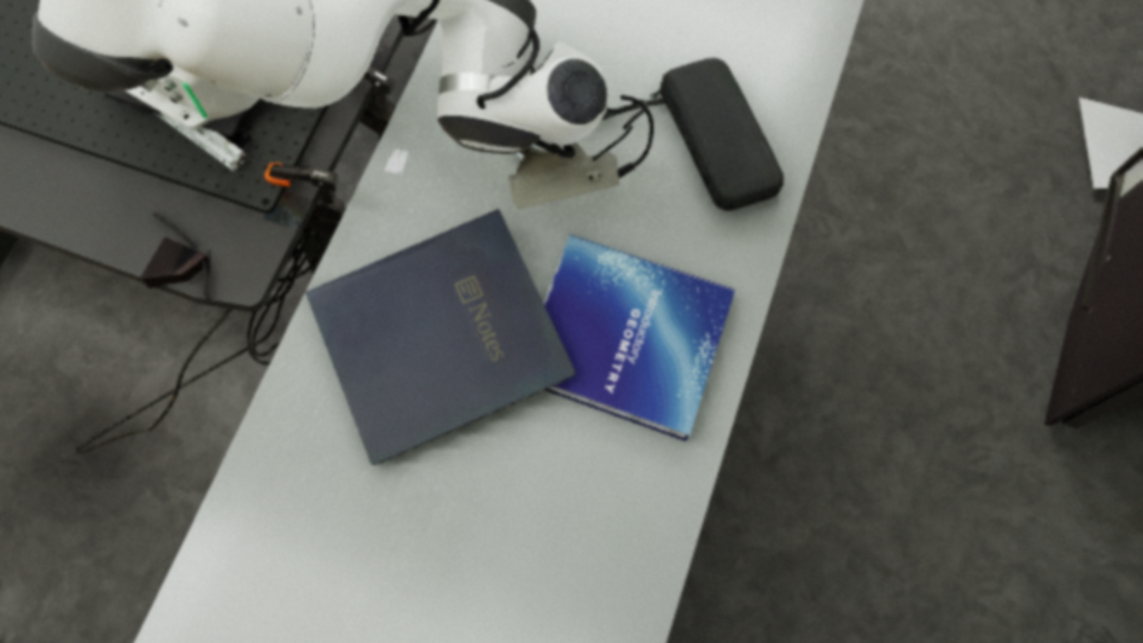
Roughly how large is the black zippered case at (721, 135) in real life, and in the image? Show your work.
True span ≈ 23.7 cm
Endpoints: (676, 67), (764, 200)
Span in the image = √((764 − 676)² + (200 − 67)²) = 159 px
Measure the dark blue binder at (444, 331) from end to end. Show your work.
True span ≈ 28.3 cm
Endpoints: (339, 379), (537, 290)
Span in the image = √((537 − 339)² + (379 − 290)²) = 217 px
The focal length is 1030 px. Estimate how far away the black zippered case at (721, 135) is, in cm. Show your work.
Depth = focal length × true span ÷ span in the image = 1030 × 23.7 ÷ 159 = 153.5 cm
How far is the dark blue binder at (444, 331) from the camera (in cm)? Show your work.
Depth = focal length × true span ÷ span in the image = 1030 × 28.3 ÷ 217 = 134.3 cm
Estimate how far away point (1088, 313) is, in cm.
207.4
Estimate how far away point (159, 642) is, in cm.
122.9
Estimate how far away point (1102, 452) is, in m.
2.05
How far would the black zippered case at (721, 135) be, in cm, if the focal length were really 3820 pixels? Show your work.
Depth = focal length × true span ÷ span in the image = 3820 × 23.7 ÷ 159 = 569.4 cm
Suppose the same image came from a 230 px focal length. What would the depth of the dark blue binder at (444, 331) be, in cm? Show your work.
Depth = focal length × true span ÷ span in the image = 230 × 28.3 ÷ 217 = 30.0 cm
